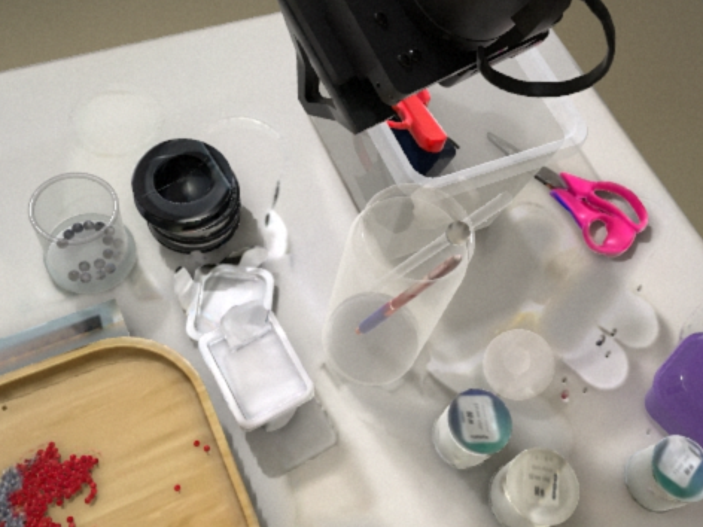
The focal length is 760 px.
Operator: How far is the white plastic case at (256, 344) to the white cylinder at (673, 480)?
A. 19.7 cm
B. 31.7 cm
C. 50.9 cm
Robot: B
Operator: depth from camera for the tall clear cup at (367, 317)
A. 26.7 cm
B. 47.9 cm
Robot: B
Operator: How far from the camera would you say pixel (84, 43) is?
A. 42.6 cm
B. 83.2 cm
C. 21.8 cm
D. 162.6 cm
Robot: D
